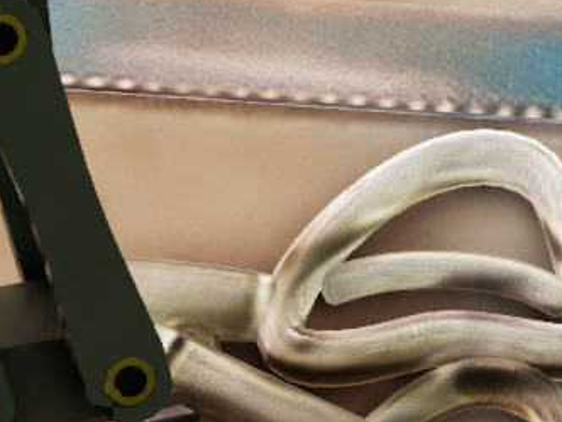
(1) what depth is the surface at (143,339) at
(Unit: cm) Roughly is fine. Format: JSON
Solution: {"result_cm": 54}
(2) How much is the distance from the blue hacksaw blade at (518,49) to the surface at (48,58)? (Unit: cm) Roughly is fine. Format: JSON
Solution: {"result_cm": 37}
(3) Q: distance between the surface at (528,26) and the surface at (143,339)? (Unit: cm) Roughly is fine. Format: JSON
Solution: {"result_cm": 36}
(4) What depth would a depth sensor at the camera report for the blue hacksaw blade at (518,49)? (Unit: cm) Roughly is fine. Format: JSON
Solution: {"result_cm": 88}
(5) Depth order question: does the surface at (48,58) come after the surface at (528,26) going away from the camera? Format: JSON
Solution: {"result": false}
